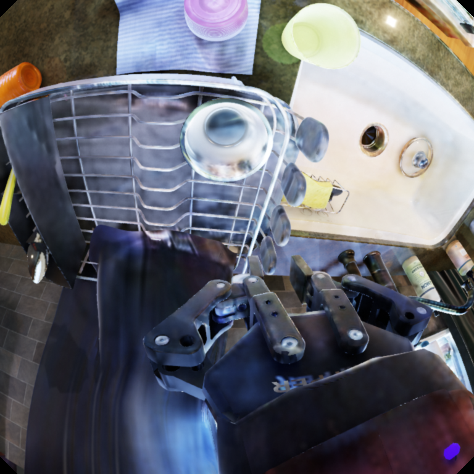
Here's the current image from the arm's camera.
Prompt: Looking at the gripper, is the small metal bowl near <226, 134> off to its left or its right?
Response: left

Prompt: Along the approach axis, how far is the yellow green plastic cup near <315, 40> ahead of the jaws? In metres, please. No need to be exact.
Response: 0.11

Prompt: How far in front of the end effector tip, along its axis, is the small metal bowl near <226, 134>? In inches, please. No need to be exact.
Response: 5

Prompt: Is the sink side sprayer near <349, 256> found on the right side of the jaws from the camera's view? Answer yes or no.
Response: yes

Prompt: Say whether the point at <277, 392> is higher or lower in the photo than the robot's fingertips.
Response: lower

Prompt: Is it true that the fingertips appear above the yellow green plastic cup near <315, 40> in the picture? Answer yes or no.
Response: no

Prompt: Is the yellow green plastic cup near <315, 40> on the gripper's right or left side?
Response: right

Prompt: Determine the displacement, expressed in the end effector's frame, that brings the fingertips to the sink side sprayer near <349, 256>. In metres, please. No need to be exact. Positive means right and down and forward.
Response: (0.26, 0.12, 0.30)

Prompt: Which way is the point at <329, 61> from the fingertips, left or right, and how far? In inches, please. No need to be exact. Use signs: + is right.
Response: 3

